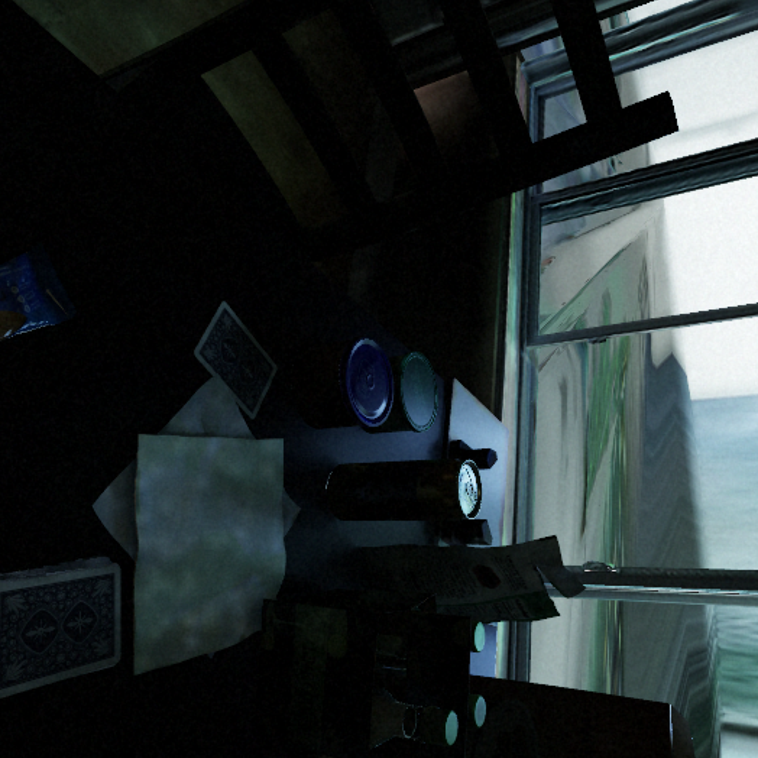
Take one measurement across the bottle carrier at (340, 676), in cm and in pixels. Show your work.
Physical span ≈ 17.2 cm
Edges: (259, 673), (468, 683)
Apparent span = √((468 - 259)² + (683 - 673)²) = 209 px
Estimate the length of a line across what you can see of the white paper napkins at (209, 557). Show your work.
Physical span ≈ 16.5 cm
Edges: (207, 653), (212, 436)
Apparent span = √((212 - 207)² + (653 - 436)²) = 217 px
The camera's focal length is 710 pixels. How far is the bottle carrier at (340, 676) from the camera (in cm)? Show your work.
Depth = focal length · physical span / apparent span = 710 · 17.2 / 209 = 58.4 cm
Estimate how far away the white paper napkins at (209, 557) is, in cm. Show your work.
Depth = focal length · physical span / apparent span = 710 · 16.5 / 217 = 54.0 cm
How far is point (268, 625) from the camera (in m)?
0.60
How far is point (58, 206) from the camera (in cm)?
48.0
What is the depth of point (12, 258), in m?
0.45
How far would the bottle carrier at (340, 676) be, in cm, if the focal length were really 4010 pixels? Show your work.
Depth = focal length · physical span / apparent span = 4010 · 17.2 / 209 = 330.0 cm
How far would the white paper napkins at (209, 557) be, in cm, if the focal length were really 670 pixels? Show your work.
Depth = focal length · physical span / apparent span = 670 · 16.5 / 217 = 50.9 cm
